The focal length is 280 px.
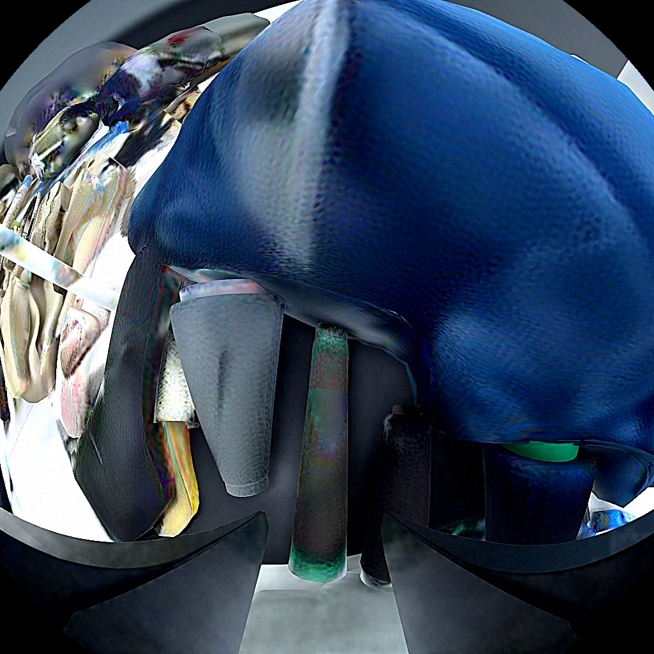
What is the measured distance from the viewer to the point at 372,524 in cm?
11.0

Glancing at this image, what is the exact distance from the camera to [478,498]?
0.401 feet

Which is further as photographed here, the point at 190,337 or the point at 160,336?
the point at 160,336

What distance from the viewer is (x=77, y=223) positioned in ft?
0.684

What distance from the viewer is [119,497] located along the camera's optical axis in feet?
0.400

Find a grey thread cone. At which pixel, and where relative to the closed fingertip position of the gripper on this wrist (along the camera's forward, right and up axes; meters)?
(240,357), offset (0.033, -0.038, 0.060)

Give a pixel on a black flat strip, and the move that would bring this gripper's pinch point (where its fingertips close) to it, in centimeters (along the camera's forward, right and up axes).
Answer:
(140,463), offset (3.8, -11.0, -0.8)

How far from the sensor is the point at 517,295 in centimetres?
7.6

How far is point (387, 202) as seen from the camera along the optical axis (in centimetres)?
7.9

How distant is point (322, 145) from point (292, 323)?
0.366ft

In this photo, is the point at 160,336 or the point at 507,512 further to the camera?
the point at 160,336

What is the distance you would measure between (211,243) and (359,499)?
6.09 inches

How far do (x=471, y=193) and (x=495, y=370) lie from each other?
62 mm

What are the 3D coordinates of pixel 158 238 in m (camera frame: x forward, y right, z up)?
(0.149, -0.108, 0.057)

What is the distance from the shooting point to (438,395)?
104mm

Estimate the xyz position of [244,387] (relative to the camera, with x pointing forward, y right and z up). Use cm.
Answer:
(12.2, -3.8, -2.8)

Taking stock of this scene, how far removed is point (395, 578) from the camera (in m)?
0.061

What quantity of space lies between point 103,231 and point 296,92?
0.990 ft
